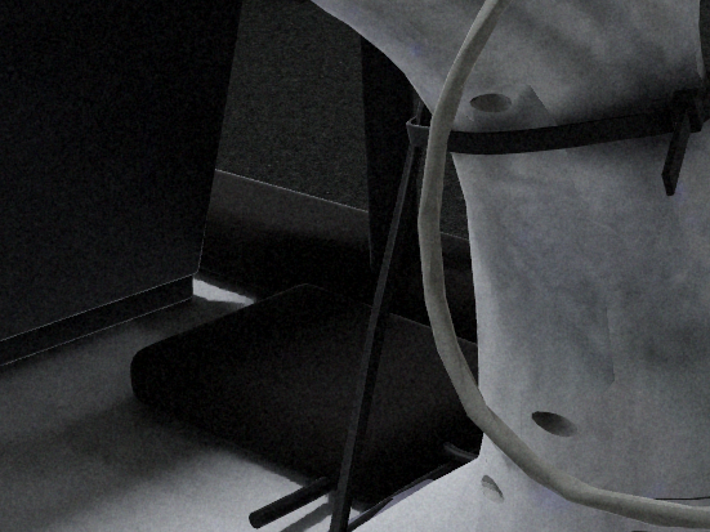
Looking at this photo, what's the depth of the spot at pixel <121, 291>? -> Estimated at 111.0 cm.
Estimate how far from the lens the spot at pixel <451, 464> is. -> 93.8 cm from the camera.
For the log: distance between the spot at pixel <451, 464> and the spot at pixel <647, 501>? -> roughly 59.4 cm
How far does the camera sit from the spot at pixel <47, 369>? -> I'd estimate 107.8 cm.
Which one is less deep in the scene, the spot at pixel <647, 501> or the spot at pixel <74, 227>? -> Pretty sure it's the spot at pixel <647, 501>.
How far away does the spot at pixel <10, 415> sit from the point where this was shot? -> Looks like 102.8 cm.
